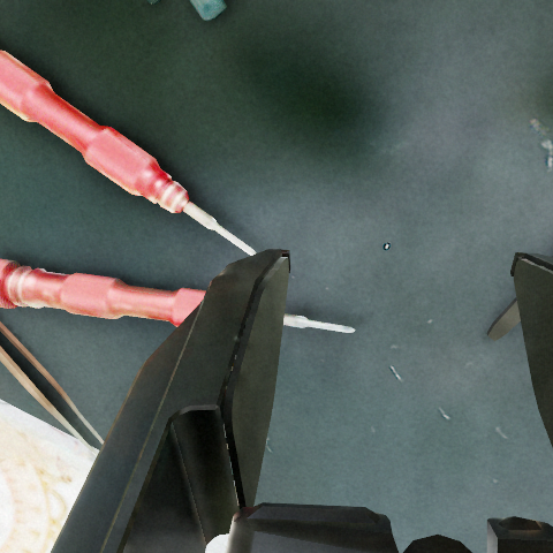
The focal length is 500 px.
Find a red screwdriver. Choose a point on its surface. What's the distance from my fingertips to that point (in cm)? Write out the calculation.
Where the fingertips would meet: at (405, 260), depth ≈ 10.9 cm
Red screwdriver: at (116, 149), depth ≈ 14.3 cm
Forward = object depth - fingertip depth = 14.3 - 10.9 = 3.4 cm
Right of the fingertips ≈ -7.9 cm
Down from the fingertips ≈ -3.3 cm
Total distance = sqrt(forward^2 + right^2 + down^2) = sqrt(3.4^2 + (-7.9)^2 + (-3.3)^2) = 9.2 cm
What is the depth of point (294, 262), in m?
0.157
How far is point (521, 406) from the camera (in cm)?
16.3
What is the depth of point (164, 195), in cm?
14.6
